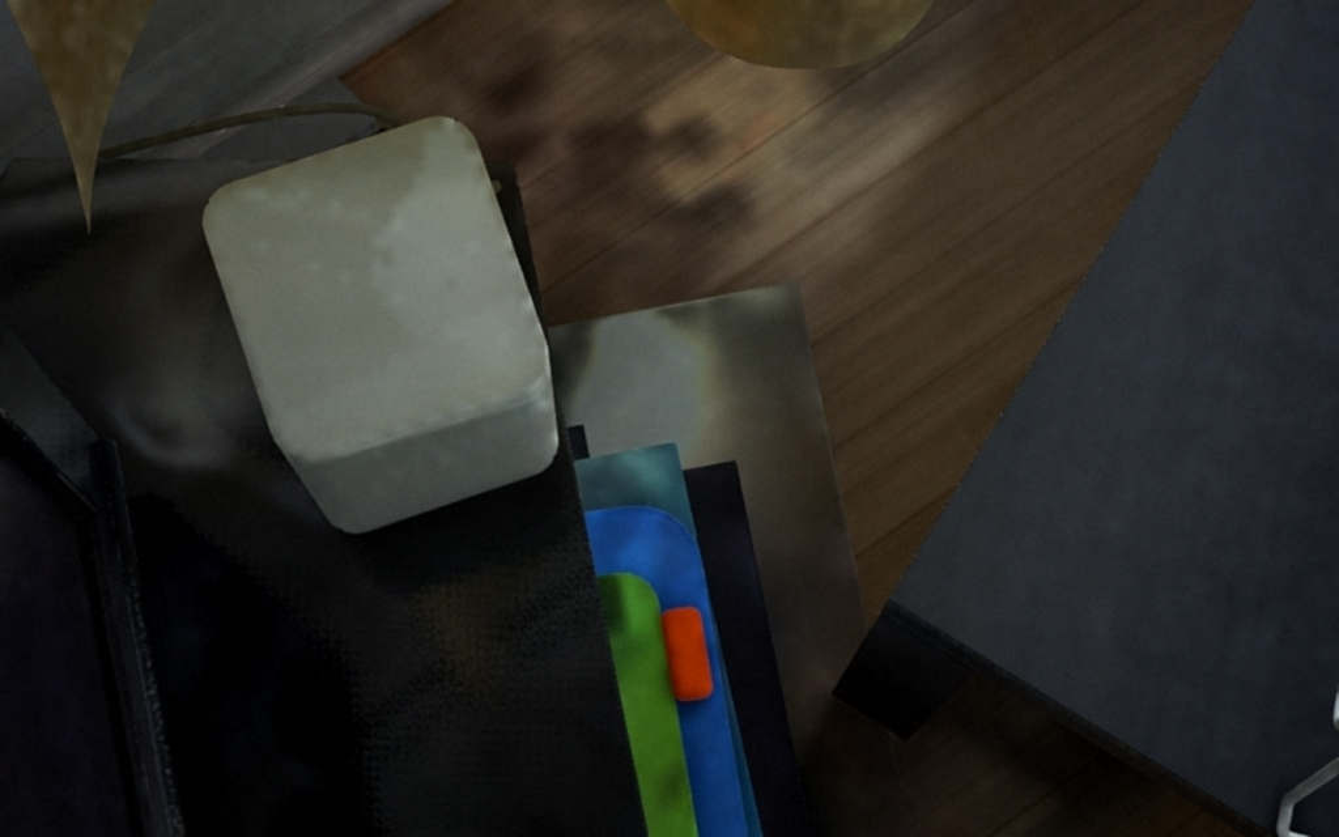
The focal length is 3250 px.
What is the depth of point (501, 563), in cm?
129.4
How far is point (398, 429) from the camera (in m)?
1.097
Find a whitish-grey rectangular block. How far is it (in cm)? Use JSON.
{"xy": [412, 314], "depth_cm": 110.3}
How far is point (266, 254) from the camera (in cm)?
110.6
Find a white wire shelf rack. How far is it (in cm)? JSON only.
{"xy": [1323, 776], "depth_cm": 127.5}
